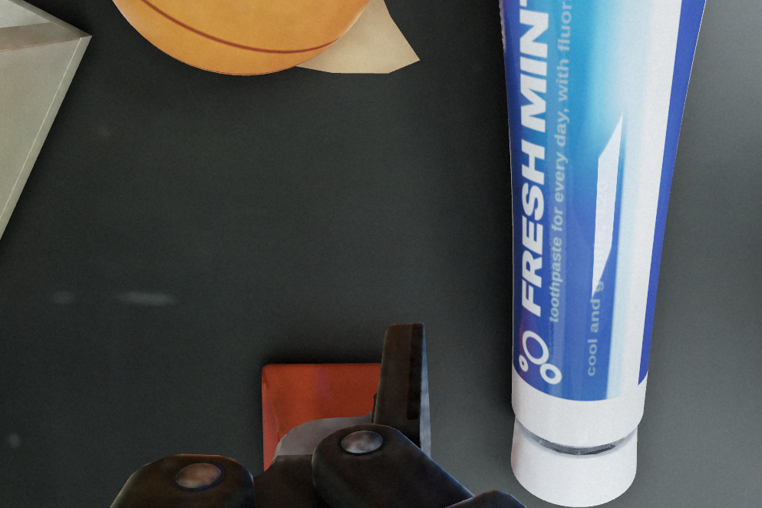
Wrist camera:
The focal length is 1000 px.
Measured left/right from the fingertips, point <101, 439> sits thirteen centimetres to the left.
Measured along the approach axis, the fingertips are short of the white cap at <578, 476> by six centimetres.
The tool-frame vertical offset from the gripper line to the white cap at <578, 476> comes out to six centimetres down.
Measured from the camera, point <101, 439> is twenty-eight centimetres away.
